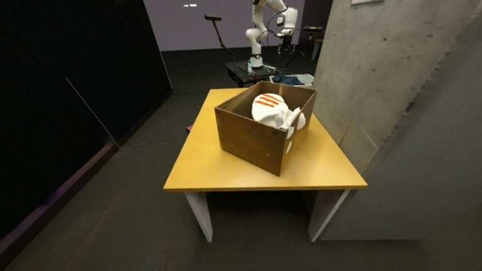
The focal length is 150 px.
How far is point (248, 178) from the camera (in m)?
0.71
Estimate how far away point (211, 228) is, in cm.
116.2
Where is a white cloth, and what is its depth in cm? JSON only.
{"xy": [292, 117], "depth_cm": 60.4}
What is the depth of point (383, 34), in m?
0.56
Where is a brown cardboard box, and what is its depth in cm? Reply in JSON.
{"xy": [232, 139], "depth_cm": 76.4}
